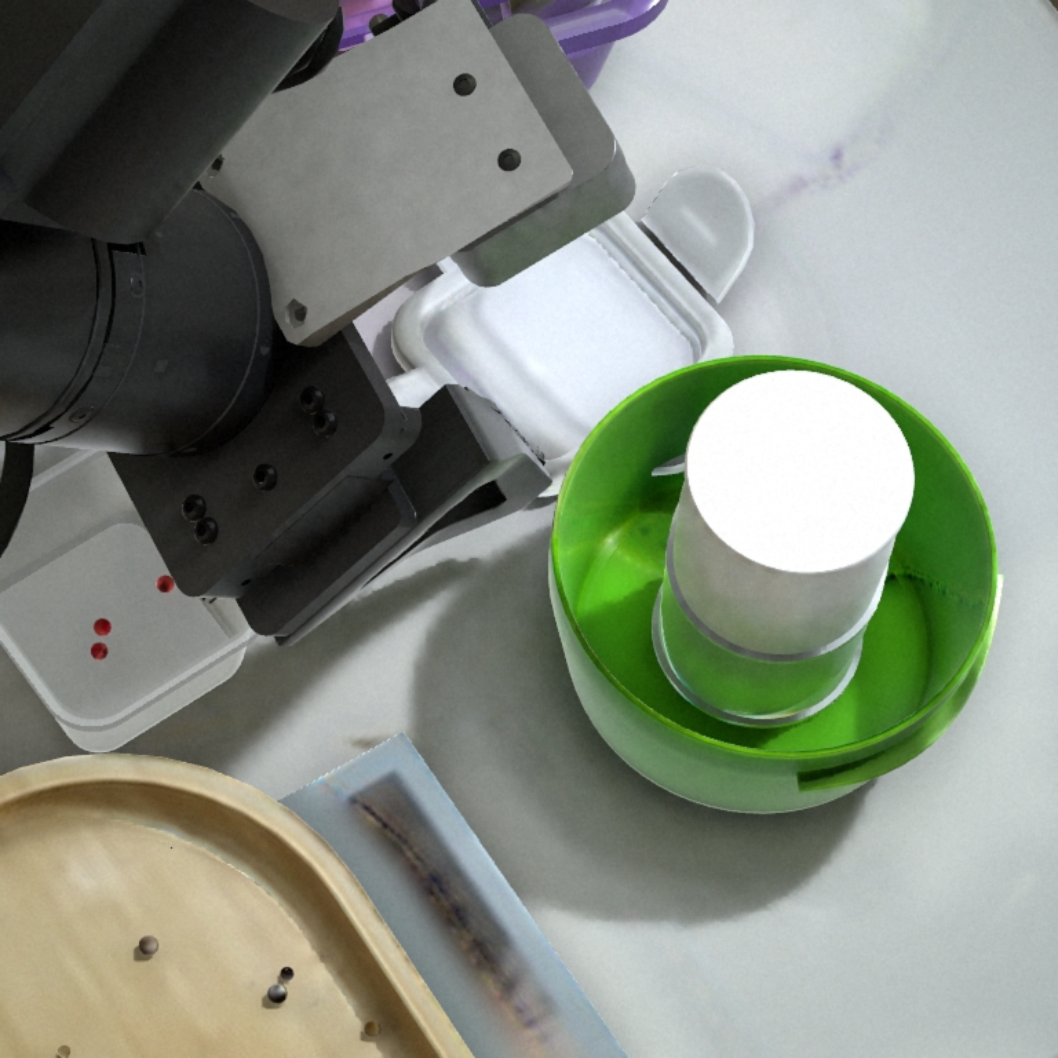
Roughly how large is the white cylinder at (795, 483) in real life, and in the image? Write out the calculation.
True size ≈ 6.6 cm
Endpoints: (752, 661), (823, 374)
Size in pixels = √((823 − 752)² + (661 − 374)²) = 296 px
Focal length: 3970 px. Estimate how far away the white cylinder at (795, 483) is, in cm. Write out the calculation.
Distance from the camera = focal length × true size / size in pixels = 3970 × 6.6 / 296 = 88.5 cm
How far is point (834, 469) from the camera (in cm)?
83.6
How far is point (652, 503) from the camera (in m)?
0.933
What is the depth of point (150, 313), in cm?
78.9
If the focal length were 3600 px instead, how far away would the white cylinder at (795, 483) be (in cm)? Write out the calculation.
Distance from the camera = focal length × true size / size in pixels = 3600 × 6.6 / 296 = 80.3 cm
